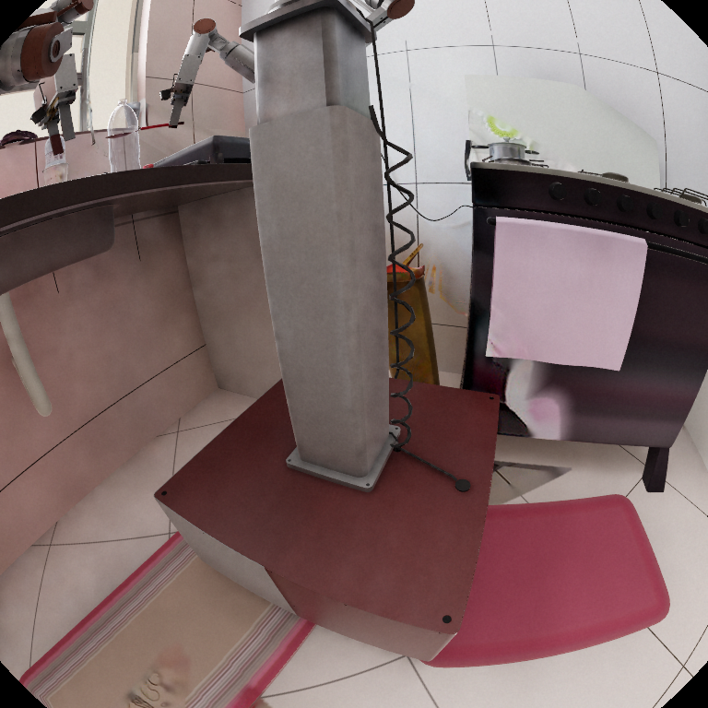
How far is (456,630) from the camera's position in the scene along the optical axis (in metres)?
0.29

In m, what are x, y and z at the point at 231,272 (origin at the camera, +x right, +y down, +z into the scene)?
(-0.442, -0.295, 1.086)

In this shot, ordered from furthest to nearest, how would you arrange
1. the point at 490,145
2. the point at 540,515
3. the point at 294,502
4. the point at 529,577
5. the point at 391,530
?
the point at 490,145, the point at 540,515, the point at 529,577, the point at 294,502, the point at 391,530

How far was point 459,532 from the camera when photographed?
43.0cm

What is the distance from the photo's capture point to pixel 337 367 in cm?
44.6

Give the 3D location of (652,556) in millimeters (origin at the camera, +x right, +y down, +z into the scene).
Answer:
(805, 547, 477)

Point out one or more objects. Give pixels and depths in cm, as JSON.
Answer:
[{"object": "sink", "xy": [53, 244], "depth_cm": 38.9}]

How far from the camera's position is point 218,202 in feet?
3.19

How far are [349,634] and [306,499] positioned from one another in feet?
0.96

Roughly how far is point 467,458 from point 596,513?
0.55 meters

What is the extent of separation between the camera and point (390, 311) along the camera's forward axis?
1.06 meters

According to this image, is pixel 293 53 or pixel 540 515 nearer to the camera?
pixel 293 53

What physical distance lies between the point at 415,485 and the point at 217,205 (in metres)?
1.06

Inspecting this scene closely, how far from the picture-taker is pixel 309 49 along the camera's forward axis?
264 mm

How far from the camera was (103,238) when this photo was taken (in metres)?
0.50

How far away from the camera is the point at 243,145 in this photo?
27.76 inches

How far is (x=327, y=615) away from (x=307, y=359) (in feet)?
1.41

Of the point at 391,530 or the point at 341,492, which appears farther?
the point at 341,492
